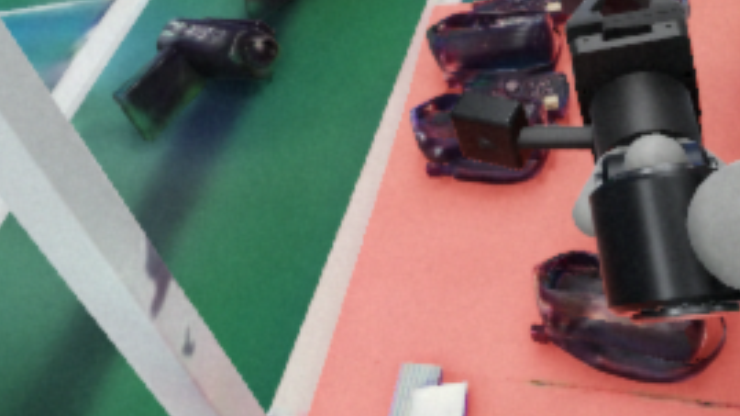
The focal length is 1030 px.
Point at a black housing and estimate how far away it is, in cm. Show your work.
Location: (471, 39)
Edges: (429, 49), (560, 49)
Size in pixels = 560 - 429 = 131 px
Real size: about 11.1 cm
Depth = focal length * real size / size in pixels = 1030 * 11.1 / 131 = 87.3 cm
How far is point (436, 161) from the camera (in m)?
0.830
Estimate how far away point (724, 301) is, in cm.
42.7
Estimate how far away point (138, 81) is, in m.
1.006
